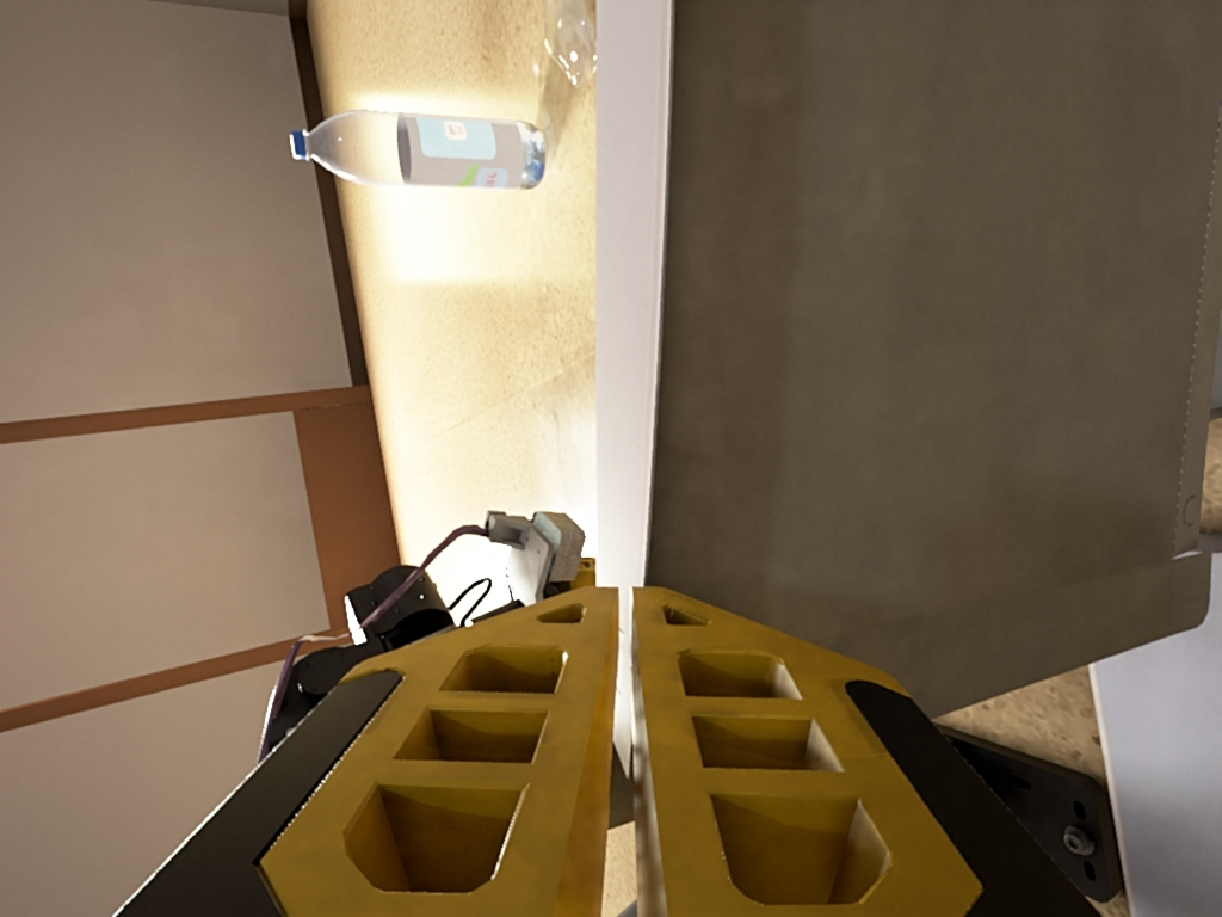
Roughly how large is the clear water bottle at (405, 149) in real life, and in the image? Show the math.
Real size ≈ 30.0 cm
Edges: (305, 143), (545, 158)
Size in pixels = √((545 - 305)² + (158 - 143)²) = 240 px
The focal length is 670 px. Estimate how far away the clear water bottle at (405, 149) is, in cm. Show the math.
Distance = focal length × real size / size in pixels = 670 × 30.0 / 240 = 83.8 cm
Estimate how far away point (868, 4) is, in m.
0.133
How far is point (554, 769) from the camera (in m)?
0.052
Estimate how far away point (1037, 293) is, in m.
0.169
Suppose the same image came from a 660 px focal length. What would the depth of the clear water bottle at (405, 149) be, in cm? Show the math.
Distance = focal length × real size / size in pixels = 660 × 30.0 / 240 = 82.5 cm
